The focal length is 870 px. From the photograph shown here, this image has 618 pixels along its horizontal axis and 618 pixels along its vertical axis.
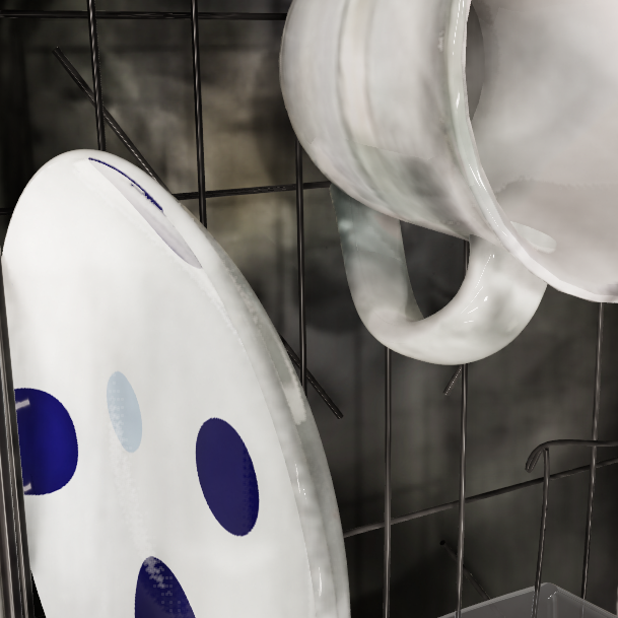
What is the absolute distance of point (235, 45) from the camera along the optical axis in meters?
0.257

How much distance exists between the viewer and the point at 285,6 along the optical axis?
10.21 inches

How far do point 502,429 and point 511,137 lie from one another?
14.0 cm

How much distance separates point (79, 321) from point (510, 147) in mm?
122

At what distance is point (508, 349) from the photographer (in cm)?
33.1

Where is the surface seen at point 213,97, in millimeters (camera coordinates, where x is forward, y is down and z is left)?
(258, -64, 29)

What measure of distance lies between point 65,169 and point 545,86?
0.131 m

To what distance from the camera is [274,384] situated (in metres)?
0.120

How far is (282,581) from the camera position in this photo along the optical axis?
156 millimetres

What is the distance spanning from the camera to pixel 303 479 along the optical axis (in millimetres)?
117

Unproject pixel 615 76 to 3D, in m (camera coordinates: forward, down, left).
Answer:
(0.210, -0.057, -0.075)

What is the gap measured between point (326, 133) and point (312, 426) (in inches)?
3.34

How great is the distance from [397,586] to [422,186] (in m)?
0.208

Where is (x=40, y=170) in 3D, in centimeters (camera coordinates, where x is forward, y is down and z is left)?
(17.5, -2.8, 5.5)

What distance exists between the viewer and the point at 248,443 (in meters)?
0.158

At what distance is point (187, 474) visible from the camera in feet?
0.592

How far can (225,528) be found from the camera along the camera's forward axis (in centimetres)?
17.1
